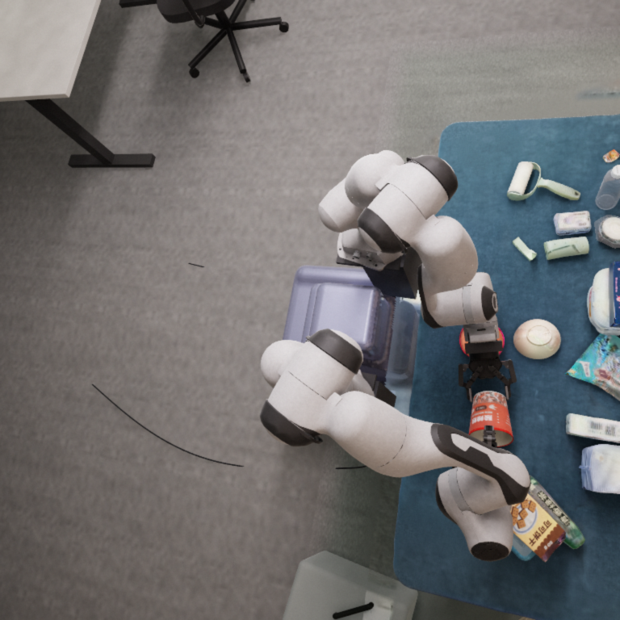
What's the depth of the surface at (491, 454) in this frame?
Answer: Approx. 0.97 m
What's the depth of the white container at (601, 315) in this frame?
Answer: Approx. 1.33 m
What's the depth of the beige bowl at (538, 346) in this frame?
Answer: Approx. 1.42 m
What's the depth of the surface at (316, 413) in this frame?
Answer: Approx. 0.90 m
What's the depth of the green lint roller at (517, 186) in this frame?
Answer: Approx. 1.57 m
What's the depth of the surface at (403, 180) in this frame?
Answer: Approx. 1.03 m
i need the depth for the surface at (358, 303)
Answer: Approx. 1.63 m
